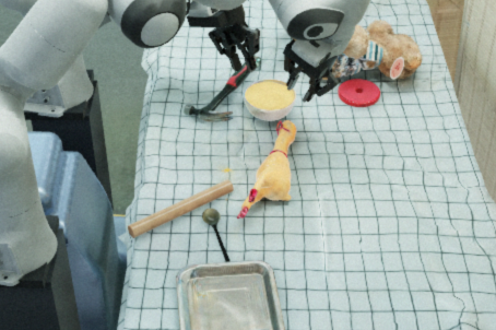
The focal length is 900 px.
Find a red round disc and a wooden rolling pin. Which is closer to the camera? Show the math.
Red round disc: pixel (350, 94), depth ≈ 207.3 cm
Wooden rolling pin: pixel (182, 204), depth ≈ 181.1 cm
Comparison: 181.1 < 207.3
Answer: wooden rolling pin
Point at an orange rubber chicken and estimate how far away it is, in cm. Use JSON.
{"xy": [279, 174], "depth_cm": 180.6}
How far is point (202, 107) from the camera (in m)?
2.093
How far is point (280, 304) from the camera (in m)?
1.604
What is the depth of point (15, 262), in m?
1.673
